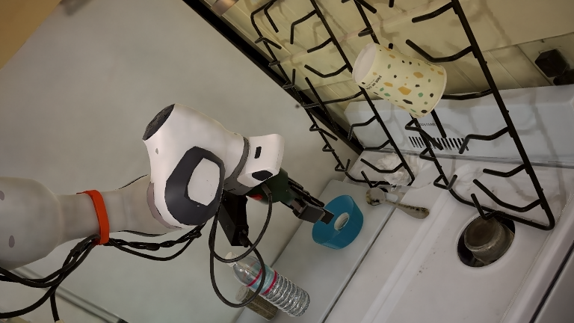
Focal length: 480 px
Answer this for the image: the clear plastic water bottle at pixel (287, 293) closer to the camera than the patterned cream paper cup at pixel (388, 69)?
no

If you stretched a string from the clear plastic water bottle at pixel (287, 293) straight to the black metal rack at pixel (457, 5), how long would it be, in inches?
23.8 in

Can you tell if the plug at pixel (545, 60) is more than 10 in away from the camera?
yes

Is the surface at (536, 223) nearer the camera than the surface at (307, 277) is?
yes

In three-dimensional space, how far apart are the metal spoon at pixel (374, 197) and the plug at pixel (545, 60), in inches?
18.3 in

